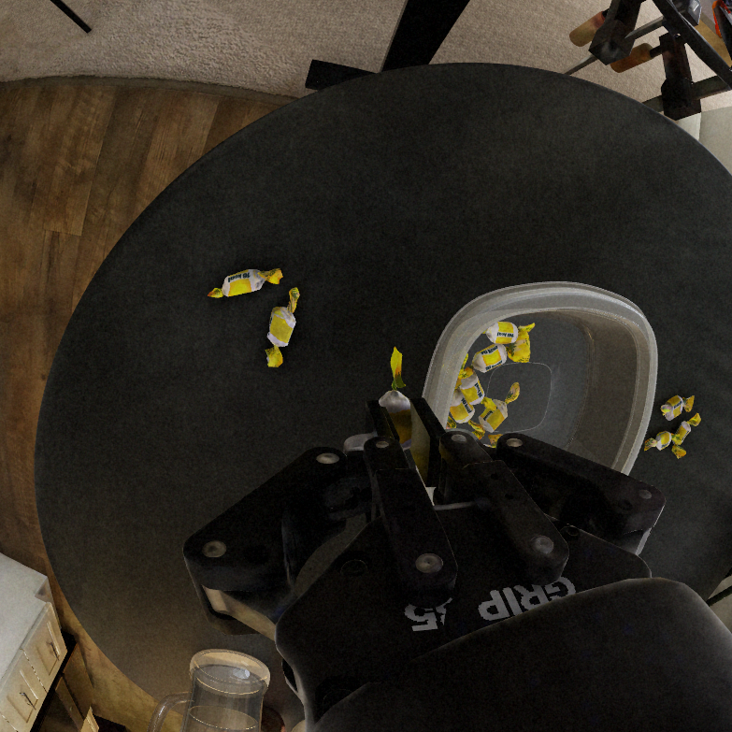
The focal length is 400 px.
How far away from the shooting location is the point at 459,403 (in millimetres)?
262

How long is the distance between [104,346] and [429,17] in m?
0.624

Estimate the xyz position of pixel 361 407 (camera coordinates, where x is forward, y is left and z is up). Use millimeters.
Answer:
(272, 3, -28)

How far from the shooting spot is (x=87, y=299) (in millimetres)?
226

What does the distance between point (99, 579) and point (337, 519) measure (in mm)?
360

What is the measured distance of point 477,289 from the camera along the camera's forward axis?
25.6 centimetres

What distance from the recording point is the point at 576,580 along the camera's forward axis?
6.9 centimetres

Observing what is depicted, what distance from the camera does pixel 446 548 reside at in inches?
2.89

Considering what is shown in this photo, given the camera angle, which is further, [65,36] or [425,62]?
[65,36]

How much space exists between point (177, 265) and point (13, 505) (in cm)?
161.5

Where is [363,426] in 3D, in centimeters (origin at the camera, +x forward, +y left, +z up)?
(27.6, 0.2, -4.2)

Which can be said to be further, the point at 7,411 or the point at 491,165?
the point at 7,411

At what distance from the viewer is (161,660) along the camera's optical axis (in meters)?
0.348

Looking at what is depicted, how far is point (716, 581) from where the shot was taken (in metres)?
0.464

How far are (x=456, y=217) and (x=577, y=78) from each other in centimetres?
15.9

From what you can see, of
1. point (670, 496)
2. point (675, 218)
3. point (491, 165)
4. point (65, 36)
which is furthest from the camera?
point (65, 36)

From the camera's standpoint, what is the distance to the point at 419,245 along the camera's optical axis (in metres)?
0.244
